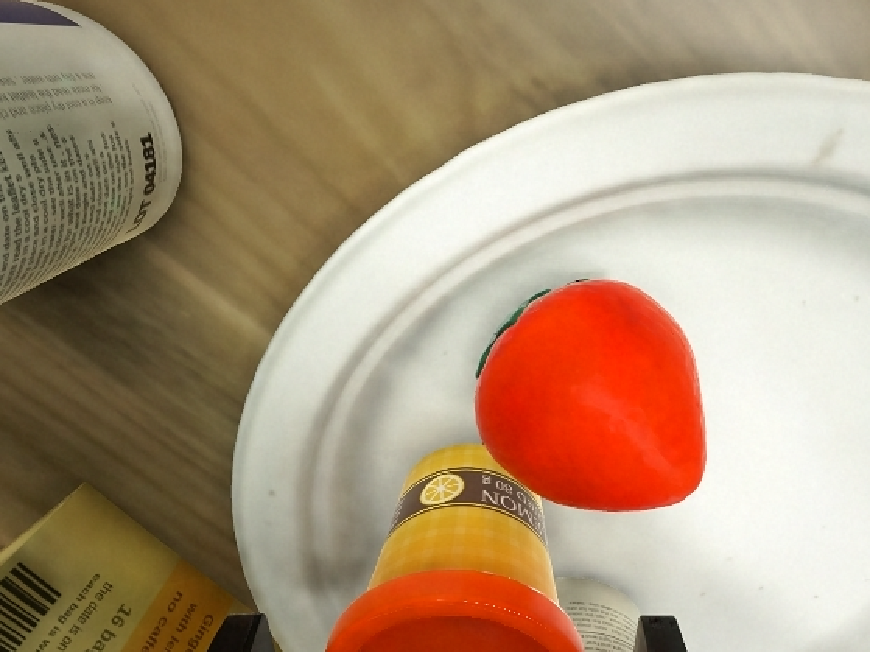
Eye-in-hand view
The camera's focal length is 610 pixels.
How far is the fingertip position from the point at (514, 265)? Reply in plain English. Estimated at 7.5 cm.
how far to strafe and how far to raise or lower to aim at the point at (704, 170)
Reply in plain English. Needs 4.6 cm right and 8.7 cm up to point at the point at (704, 170).
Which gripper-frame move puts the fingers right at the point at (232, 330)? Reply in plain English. Looks like 5.4 cm left, 4.7 cm up and 4.0 cm forward.
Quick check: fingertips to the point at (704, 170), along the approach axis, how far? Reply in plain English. The point at (704, 170): 2.0 cm.
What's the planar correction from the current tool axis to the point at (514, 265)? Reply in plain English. The alignment correction needed for the point at (514, 265) in the gripper's own frame is 1.2 cm right and 6.4 cm up.
